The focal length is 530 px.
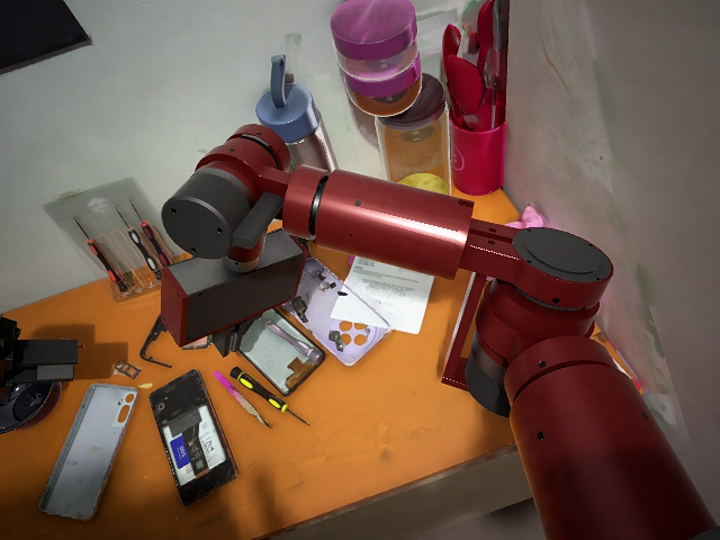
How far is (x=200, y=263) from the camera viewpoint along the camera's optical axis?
53.7cm

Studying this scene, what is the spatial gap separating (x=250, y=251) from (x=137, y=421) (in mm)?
360

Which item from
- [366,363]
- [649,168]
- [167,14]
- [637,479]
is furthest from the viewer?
[366,363]

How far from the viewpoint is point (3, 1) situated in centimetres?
50.3

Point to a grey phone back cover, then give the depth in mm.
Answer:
(87,474), 697 mm

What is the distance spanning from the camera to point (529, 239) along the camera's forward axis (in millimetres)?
401

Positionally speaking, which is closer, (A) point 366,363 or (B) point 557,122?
(B) point 557,122

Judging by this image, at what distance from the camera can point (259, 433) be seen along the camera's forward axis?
68.6 cm

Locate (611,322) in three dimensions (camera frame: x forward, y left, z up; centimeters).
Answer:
(63.6, -30.5, -6.4)

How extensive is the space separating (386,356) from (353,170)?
299 millimetres

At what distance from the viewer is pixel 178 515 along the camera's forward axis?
651mm

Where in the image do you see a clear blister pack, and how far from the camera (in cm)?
[135, 244], 77.9 cm

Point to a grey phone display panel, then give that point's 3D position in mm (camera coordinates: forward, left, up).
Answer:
(255, 342), at (746, 146, -102)

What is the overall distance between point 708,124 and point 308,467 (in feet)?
1.78

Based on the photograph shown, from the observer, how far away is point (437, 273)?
1.311ft

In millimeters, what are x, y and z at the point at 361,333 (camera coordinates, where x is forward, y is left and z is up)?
(730, -3, -88)

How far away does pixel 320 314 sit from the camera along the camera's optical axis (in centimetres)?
75.7

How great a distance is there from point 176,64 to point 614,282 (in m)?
0.55

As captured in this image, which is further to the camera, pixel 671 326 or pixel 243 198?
pixel 671 326

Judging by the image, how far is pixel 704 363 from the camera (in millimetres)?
481
